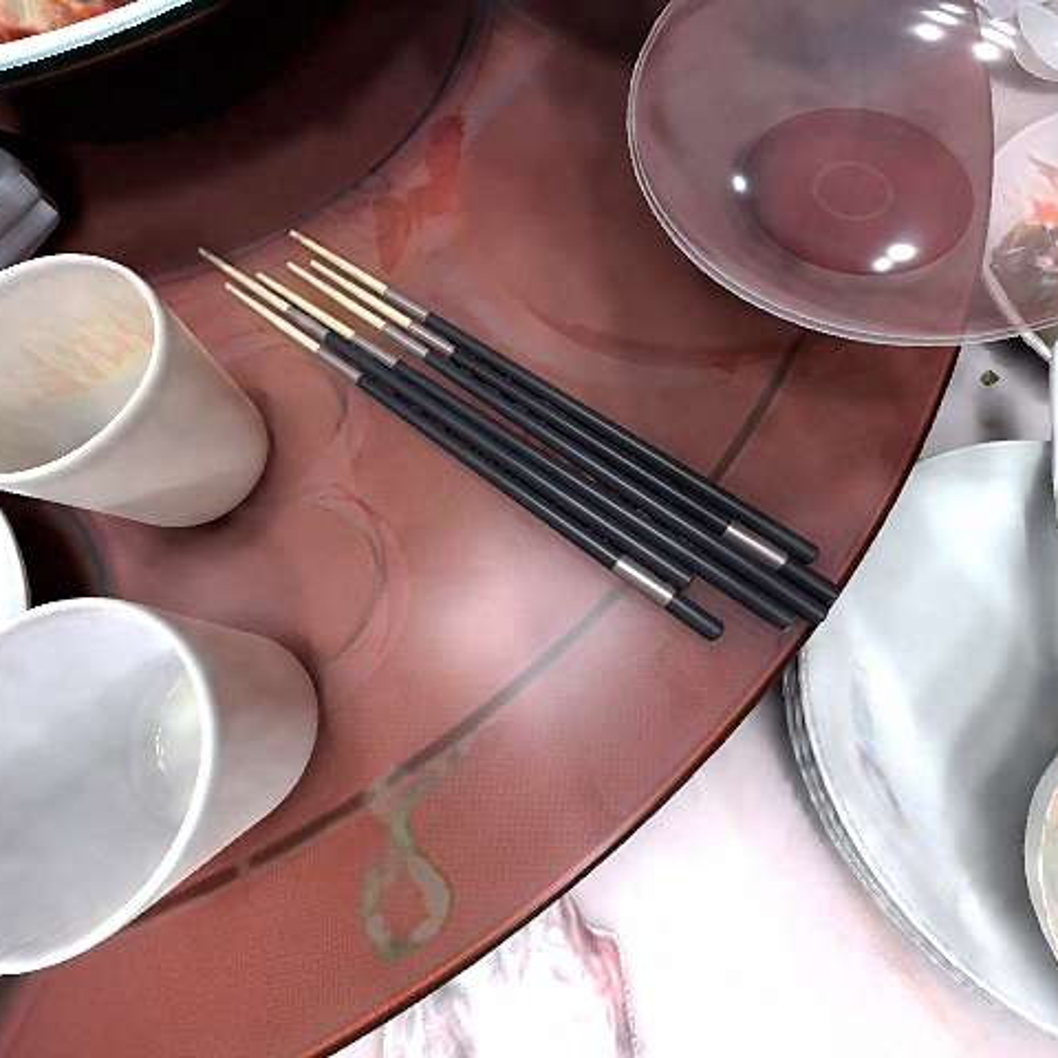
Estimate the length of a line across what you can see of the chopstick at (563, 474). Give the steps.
Physical size: about 26.5 cm
Edge pixels: (256, 274), (793, 624)
Size in the image = sqrt((793 - 256)^2 + (624 - 274)^2) = 641 px
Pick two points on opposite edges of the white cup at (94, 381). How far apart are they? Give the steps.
Physical size: about 7.2 cm
Edge pixels: (66, 504), (121, 264)
Size in the image = sqrt((121 - 66)^2 + (504 - 264)^2) = 246 px
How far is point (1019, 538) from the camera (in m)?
0.196
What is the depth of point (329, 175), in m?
0.236
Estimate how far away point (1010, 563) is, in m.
0.194
